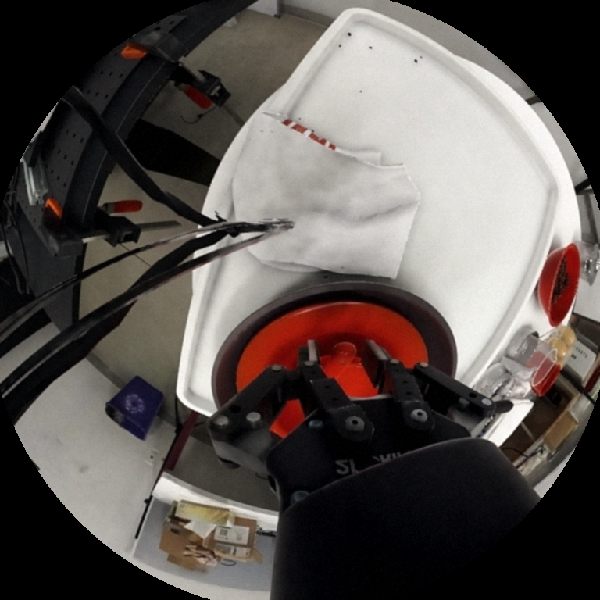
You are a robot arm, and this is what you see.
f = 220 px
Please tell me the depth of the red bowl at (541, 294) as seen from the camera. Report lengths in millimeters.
It's roughly 208 mm from the lens.
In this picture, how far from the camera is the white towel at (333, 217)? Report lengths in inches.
7.9 in or so.
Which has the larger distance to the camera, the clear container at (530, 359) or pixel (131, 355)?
Pixel (131, 355) is further away.
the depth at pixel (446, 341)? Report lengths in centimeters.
Approximately 20.6 cm.
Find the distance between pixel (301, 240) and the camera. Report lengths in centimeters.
Its depth is about 20.1 cm.
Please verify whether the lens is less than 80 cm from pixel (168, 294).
No.
